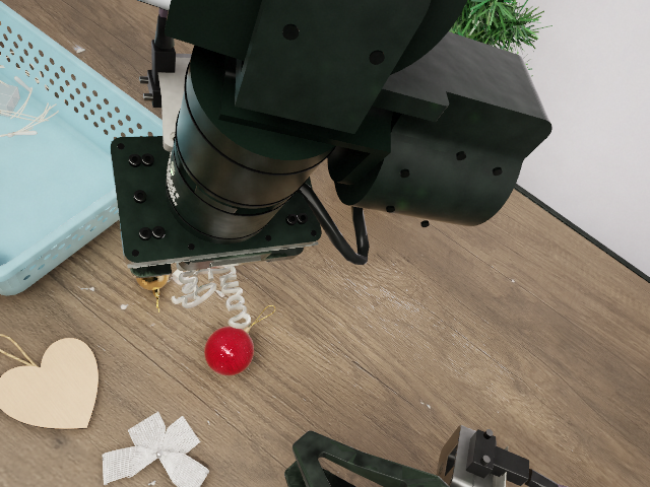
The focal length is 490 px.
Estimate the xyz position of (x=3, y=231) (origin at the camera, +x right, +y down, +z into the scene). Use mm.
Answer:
(-299, -11, 458)

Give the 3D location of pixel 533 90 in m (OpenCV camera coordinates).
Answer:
(0.077, -0.056, 0.181)

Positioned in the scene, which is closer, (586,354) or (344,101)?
(344,101)

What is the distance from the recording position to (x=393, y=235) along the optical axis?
0.61 meters

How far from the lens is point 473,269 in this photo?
24.73 inches

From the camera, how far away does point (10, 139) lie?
0.51 m

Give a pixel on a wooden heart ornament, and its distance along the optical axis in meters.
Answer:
(63, 372), 0.409 meters

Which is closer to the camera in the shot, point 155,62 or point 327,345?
point 155,62

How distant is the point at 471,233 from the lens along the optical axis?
0.66 m

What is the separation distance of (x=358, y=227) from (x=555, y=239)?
0.58m

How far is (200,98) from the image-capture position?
0.15m

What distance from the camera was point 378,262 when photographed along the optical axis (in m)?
0.58

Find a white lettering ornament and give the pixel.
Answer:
(192, 285)

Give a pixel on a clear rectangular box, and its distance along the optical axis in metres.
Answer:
(6, 107), 0.514 metres

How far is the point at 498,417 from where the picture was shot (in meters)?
0.52

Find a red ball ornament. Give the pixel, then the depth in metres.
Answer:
(233, 355), 0.425 metres

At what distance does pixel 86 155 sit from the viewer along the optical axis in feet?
1.75

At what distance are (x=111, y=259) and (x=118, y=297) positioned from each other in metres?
0.04

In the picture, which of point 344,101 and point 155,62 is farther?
point 155,62

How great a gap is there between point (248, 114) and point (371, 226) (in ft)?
1.53

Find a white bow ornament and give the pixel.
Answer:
(151,428)

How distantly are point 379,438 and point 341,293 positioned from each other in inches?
6.07
